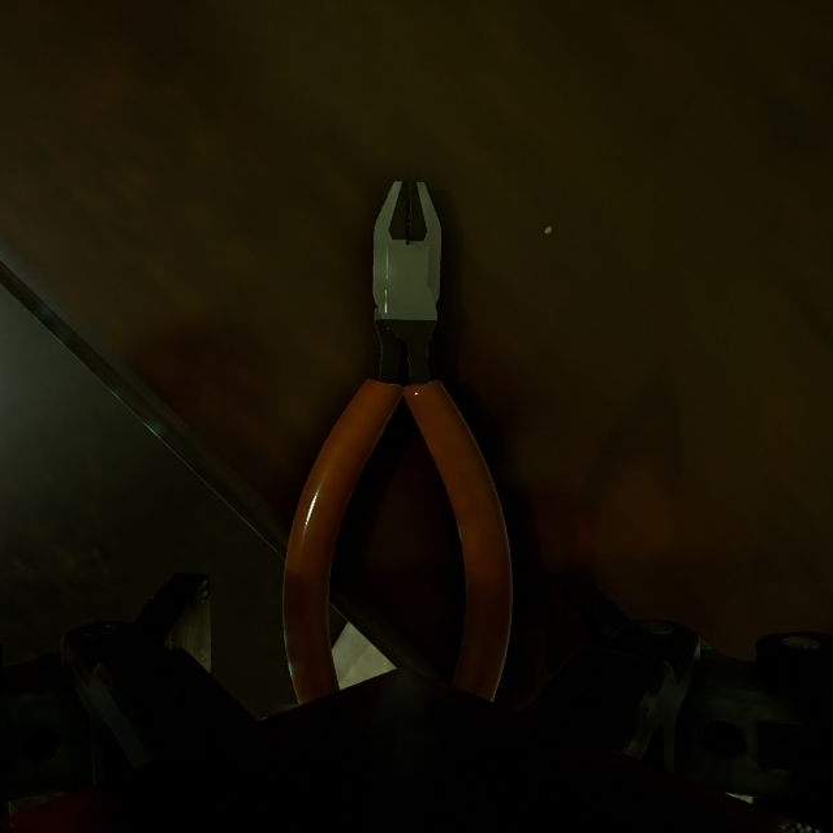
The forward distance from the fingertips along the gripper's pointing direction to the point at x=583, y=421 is 0.008 metres.
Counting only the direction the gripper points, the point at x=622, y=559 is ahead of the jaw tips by 0.008 metres.
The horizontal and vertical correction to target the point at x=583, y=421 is 0.047 metres to the right and 0.041 metres up.
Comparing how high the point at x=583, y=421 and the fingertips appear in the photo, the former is higher.
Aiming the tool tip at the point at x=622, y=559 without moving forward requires 0.056 metres to the right and 0.009 metres up.
